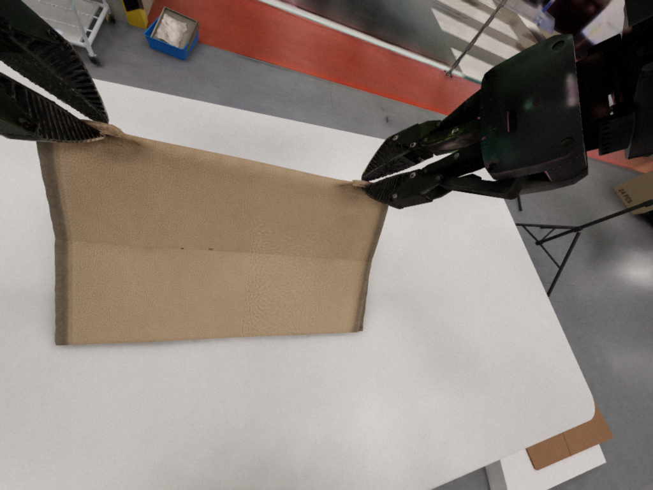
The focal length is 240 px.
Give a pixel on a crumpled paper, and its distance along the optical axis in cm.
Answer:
(173, 37), 143.4 cm

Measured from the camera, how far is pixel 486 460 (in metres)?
0.338

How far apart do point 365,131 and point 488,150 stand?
1843 millimetres

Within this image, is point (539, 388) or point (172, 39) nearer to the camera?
point (539, 388)

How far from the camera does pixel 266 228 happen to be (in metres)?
0.271

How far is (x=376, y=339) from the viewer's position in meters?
0.352

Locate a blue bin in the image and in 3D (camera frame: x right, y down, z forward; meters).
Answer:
(152, 41), at (-1.029, -1.203, 1.405)

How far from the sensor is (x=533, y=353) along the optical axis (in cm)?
44.5

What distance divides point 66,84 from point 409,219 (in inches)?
18.29

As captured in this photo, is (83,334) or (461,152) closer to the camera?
(461,152)

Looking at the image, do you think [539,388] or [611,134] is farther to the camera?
[539,388]

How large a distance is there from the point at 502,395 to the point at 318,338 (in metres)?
0.327

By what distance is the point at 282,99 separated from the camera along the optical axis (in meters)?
1.649

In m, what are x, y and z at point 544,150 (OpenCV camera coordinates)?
(0.126, -0.055, 0.137)

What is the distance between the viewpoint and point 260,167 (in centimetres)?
24.5

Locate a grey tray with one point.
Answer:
[191,27]

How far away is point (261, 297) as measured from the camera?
28.9cm

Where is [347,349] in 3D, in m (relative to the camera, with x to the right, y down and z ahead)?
(0.030, 0.146, 0.332)

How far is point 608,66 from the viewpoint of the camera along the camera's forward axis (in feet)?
0.455

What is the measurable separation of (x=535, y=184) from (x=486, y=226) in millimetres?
435
